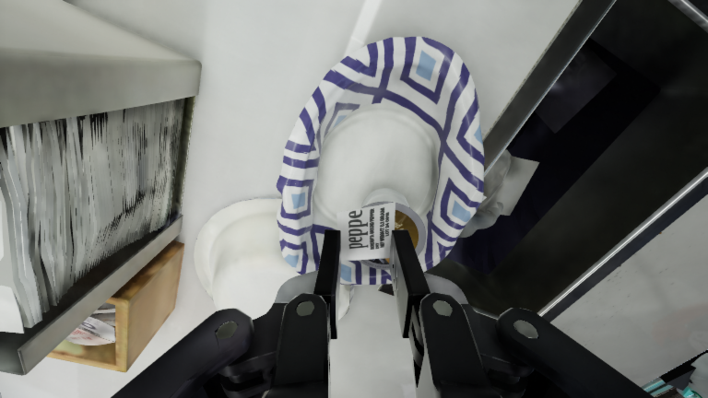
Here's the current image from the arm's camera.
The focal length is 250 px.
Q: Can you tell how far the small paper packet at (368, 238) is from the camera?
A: roughly 4.2 in
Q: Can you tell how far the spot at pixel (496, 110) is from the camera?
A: roughly 6.5 in
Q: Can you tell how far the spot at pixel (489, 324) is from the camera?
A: roughly 2.7 in
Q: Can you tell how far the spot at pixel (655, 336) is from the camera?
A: roughly 10.8 in
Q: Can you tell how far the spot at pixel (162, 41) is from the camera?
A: roughly 5.8 in
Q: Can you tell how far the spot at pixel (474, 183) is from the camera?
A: roughly 5.6 in
